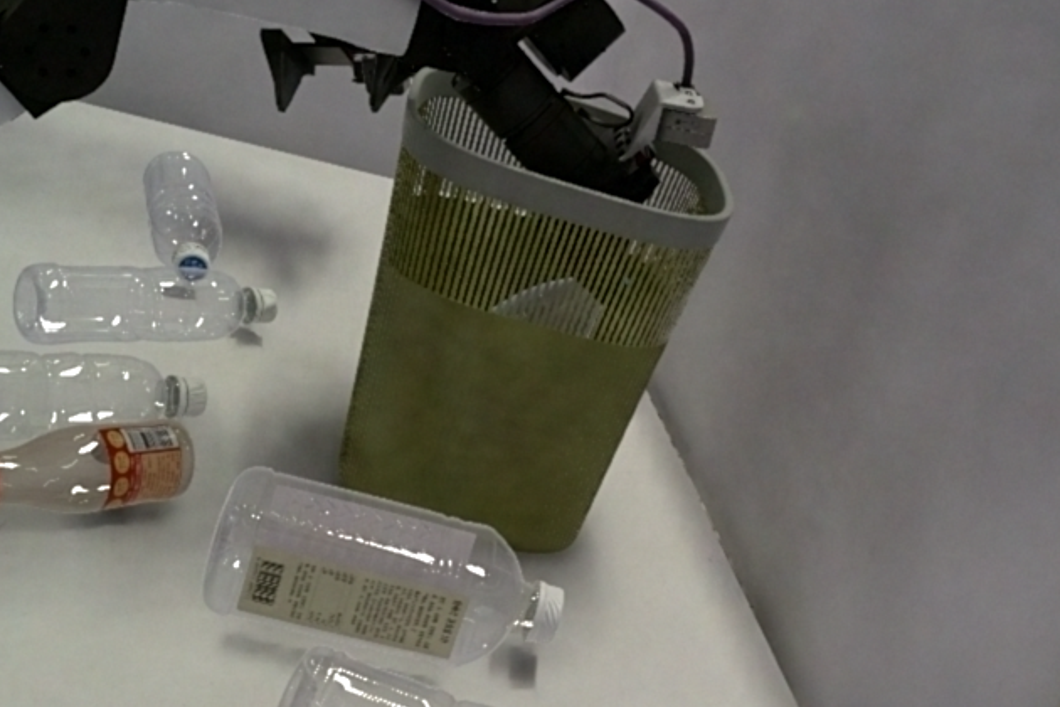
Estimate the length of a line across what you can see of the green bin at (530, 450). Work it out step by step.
Actual size ≈ 21.6 cm
Edge pixels: (375, 278), (655, 365)
Apparent size = √((655 - 375)² + (365 - 278)²) = 293 px
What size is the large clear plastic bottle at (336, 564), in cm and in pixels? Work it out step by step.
Actual size ≈ 21.9 cm
Edge pixels: (213, 534), (543, 616)
Apparent size = √((543 - 213)² + (616 - 534)²) = 340 px
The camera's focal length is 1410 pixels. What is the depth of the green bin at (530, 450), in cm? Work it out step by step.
Depth = focal length · actual size / apparent size = 1410 · 21.6 / 293 = 103.9 cm
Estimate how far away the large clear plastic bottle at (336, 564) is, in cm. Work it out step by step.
Depth = focal length · actual size / apparent size = 1410 · 21.9 / 340 = 90.8 cm
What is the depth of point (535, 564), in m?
1.107
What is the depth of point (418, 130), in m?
0.975
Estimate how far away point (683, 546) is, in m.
1.217
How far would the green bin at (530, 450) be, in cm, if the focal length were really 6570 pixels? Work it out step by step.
Depth = focal length · actual size / apparent size = 6570 · 21.6 / 293 = 484.3 cm
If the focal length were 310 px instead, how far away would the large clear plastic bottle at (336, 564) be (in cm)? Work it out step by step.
Depth = focal length · actual size / apparent size = 310 · 21.9 / 340 = 20.0 cm
